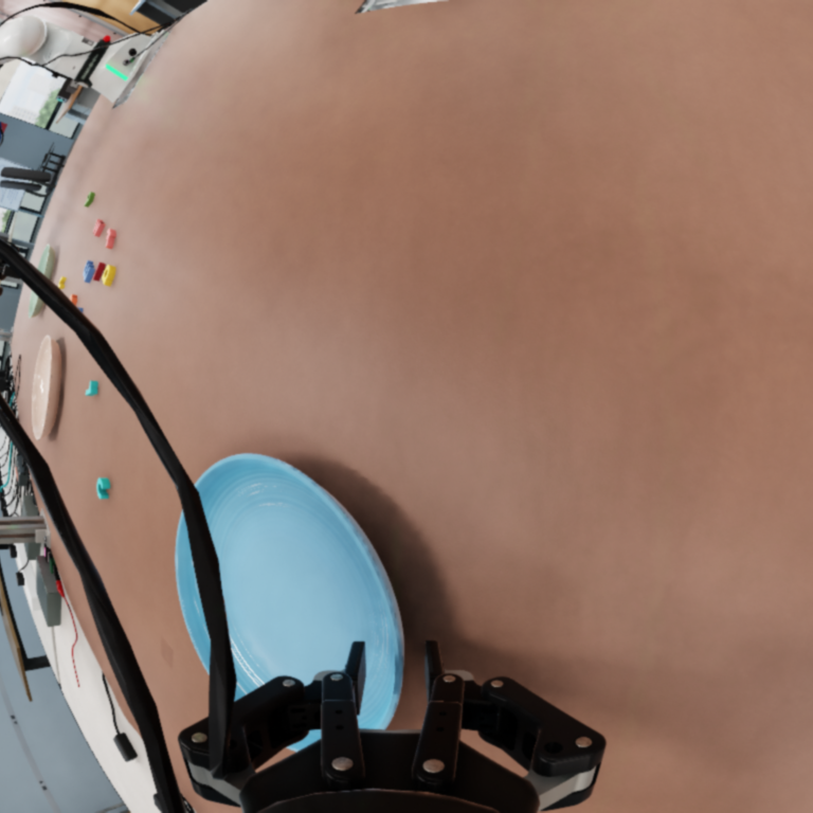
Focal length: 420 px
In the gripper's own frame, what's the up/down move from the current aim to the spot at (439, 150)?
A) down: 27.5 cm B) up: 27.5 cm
B)
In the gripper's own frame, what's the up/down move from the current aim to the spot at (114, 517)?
Up: 1.4 cm
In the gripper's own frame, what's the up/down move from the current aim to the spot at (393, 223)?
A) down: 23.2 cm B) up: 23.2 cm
B)
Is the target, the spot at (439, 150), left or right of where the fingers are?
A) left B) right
B)
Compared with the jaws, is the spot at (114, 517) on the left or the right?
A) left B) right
A)
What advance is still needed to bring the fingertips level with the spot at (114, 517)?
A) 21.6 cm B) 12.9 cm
A)
